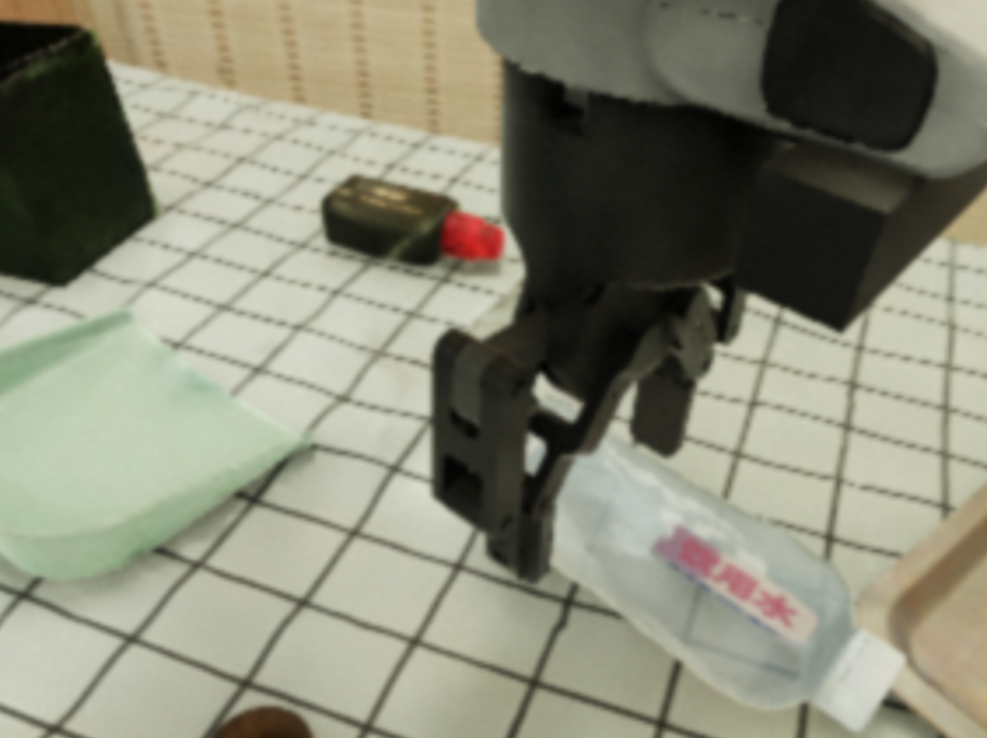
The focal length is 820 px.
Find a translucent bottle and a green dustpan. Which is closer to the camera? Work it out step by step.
Translucent bottle: at (761, 596), depth ≈ 26.2 cm
Green dustpan: at (61, 428), depth ≈ 36.3 cm
Depths: 26.2 < 36.3
Closer to the camera: translucent bottle
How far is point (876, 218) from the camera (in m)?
0.14
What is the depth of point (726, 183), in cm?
18.8
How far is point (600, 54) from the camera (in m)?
0.16
